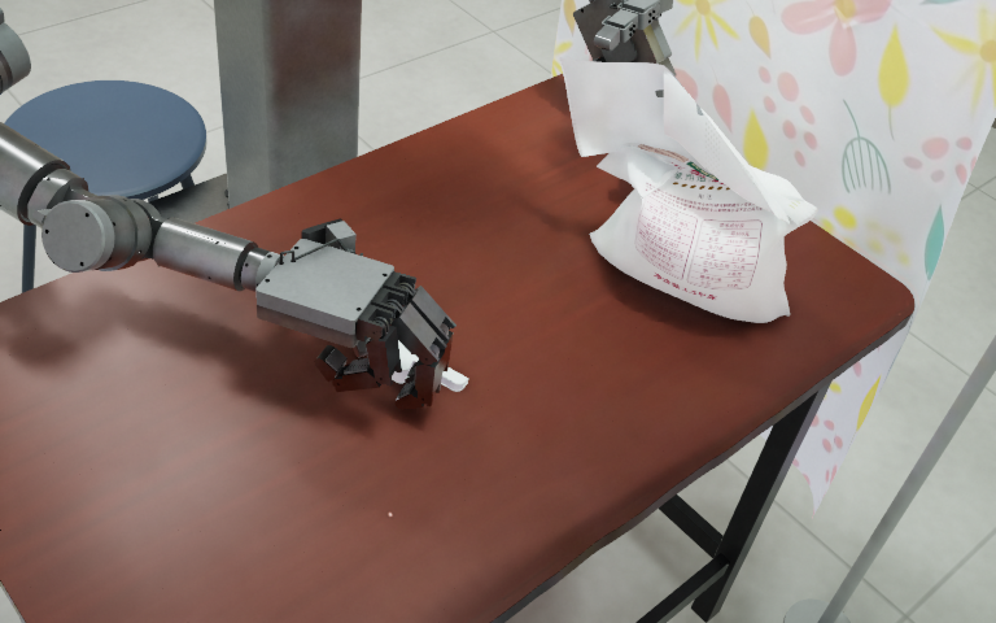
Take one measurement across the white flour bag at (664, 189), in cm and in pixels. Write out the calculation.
Real span ~ 34.0 cm
Edges: (568, 100), (788, 304)
Apparent span = sqrt((788 - 568)**2 + (304 - 100)**2) = 300 px
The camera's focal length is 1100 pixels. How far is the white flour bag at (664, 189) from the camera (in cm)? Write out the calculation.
Distance = focal length * real span / apparent span = 1100 * 34.0 / 300 = 124.7 cm
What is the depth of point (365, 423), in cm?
110.2
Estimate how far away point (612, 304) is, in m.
1.26
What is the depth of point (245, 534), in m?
1.00
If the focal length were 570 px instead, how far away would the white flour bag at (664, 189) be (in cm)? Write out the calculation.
Distance = focal length * real span / apparent span = 570 * 34.0 / 300 = 64.6 cm
